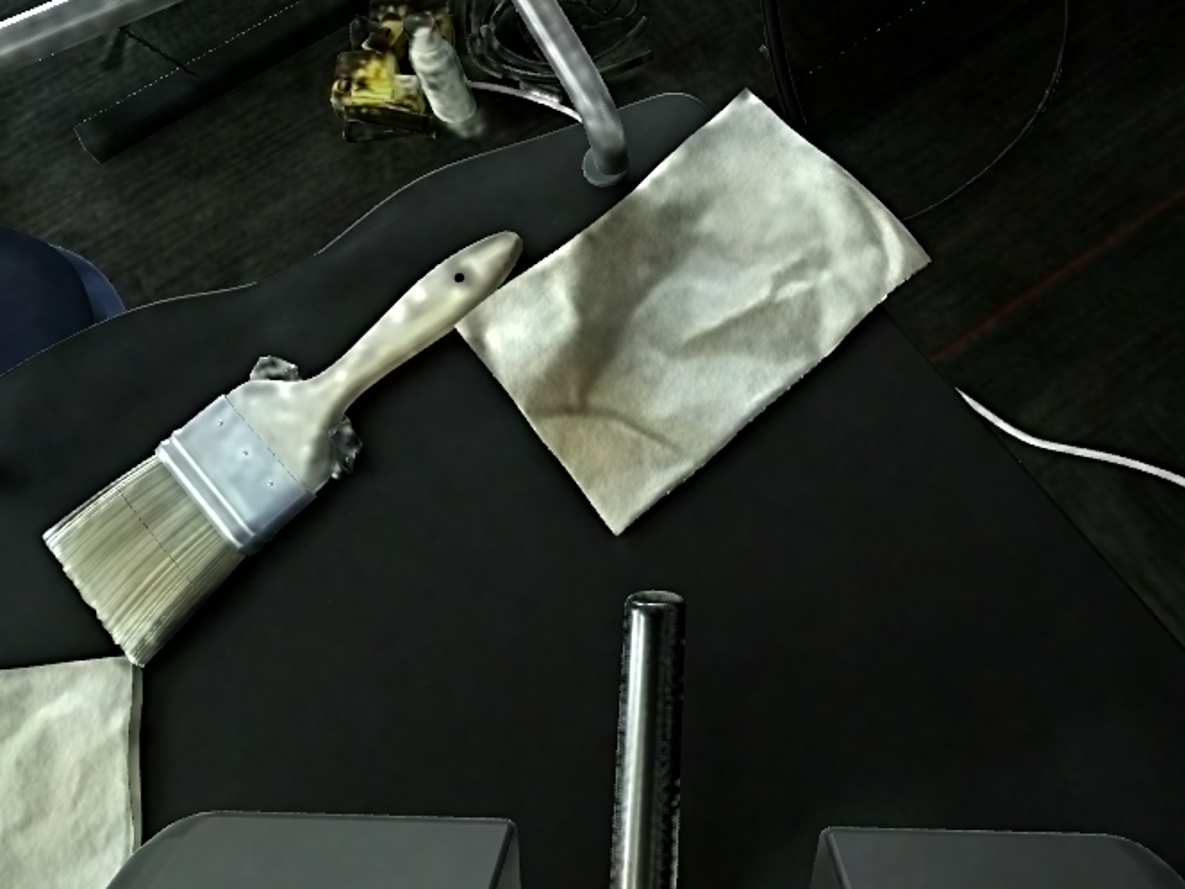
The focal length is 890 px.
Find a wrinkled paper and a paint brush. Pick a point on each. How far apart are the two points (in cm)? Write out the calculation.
Wrinkled paper: pixel (796, 234), depth ≈ 34.5 cm
Paint brush: pixel (165, 550), depth ≈ 32.0 cm
Gap in the image plane ≈ 25.9 cm
Depth gap = 34.5 − 32.0 = 2.5 cm
Total distance = √(gap in the image plane² + depth gap²) = √(25.9² + 2.5²) = 26.0 cm
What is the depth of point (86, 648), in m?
0.325
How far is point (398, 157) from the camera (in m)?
1.228
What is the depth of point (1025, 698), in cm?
30.0
